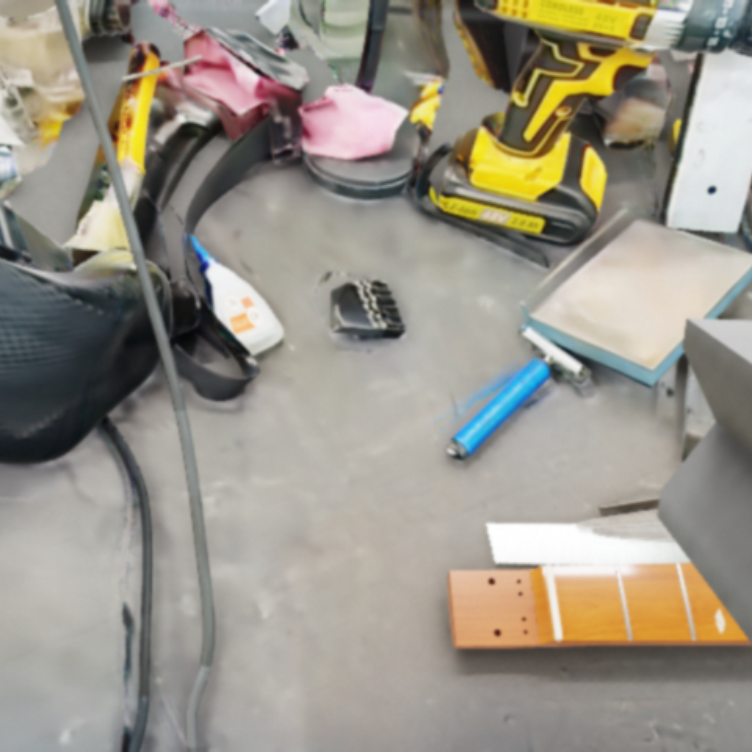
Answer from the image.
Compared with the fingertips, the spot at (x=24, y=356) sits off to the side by 15.5 cm left.
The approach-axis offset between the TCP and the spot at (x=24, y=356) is 40.1 cm.
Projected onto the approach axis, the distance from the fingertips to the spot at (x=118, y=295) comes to 42.7 cm.
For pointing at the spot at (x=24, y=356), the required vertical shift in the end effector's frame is down.
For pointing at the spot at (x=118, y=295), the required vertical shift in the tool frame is down.
